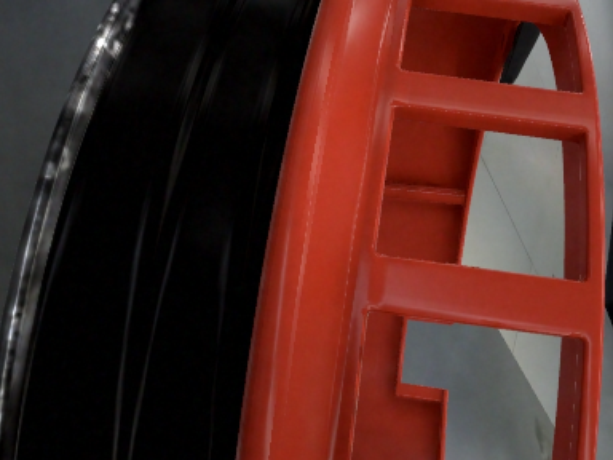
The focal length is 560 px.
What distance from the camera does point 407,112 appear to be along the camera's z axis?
0.272 ft

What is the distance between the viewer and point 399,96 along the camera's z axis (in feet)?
0.271

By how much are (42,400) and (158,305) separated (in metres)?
0.018

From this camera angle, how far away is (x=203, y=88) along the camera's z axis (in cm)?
8.2

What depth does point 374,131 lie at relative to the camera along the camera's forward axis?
80 millimetres

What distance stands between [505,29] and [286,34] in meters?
0.121

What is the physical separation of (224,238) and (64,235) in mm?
20

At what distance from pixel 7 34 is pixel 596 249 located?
10.09 inches

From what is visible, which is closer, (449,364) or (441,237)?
(441,237)

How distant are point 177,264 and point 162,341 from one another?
10mm

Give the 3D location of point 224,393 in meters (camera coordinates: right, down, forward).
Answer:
(-0.010, 0.021, 0.072)

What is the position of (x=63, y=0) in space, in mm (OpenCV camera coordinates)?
(-115, -109, 269)

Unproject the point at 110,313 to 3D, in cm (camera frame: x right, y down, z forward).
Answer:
(-2.5, 1.1, 7.1)

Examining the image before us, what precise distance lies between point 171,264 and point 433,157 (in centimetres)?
20.0

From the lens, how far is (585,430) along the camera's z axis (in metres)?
0.068

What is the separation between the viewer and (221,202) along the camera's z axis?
0.249 ft

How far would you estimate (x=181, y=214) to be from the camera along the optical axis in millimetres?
76

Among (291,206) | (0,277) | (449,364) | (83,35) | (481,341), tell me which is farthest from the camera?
(481,341)

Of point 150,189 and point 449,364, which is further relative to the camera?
point 449,364

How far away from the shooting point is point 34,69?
0.252 metres

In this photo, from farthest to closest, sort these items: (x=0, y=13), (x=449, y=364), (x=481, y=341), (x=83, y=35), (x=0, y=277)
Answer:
(x=481, y=341) → (x=449, y=364) → (x=83, y=35) → (x=0, y=13) → (x=0, y=277)

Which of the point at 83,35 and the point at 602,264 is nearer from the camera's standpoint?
the point at 602,264

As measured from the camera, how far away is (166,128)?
7.8cm
